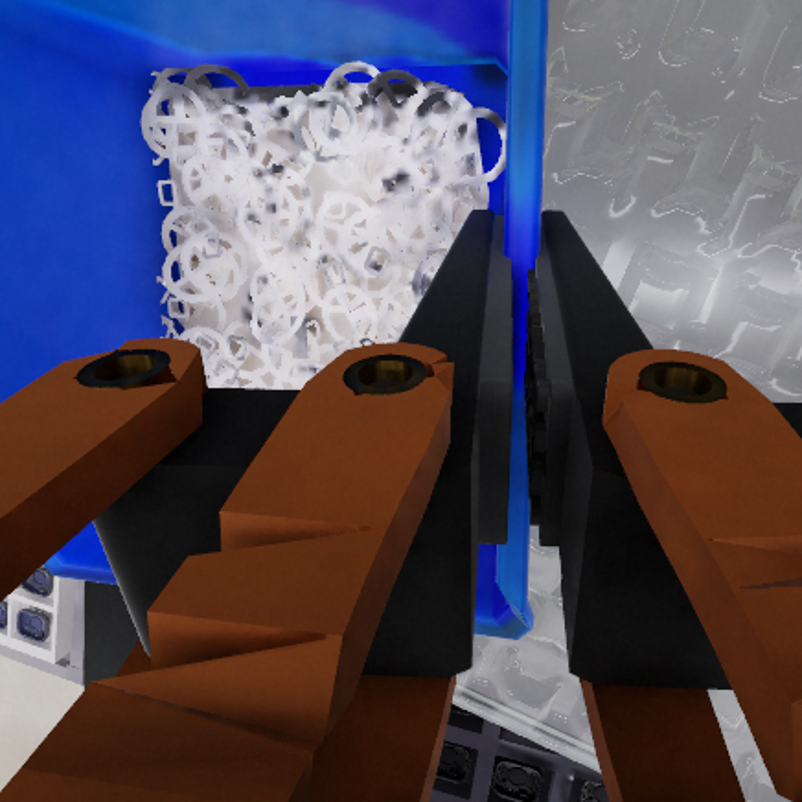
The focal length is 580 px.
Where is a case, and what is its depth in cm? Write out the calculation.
Location: (508, 775)
Opposite edges: (493, 775), (540, 787)
Span in the image = √((540 - 493)² + (787 - 775)²) = 49 px
Physical span ≈ 5.1 cm
Depth = focal length · physical span / span in the image = 580 · 5.1 / 49 = 60.4 cm
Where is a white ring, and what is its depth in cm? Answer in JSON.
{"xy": [297, 105], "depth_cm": 13.5}
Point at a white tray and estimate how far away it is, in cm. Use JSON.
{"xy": [63, 622], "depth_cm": 86.0}
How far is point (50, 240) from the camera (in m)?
0.13
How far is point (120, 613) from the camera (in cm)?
80.8
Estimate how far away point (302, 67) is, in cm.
14.0
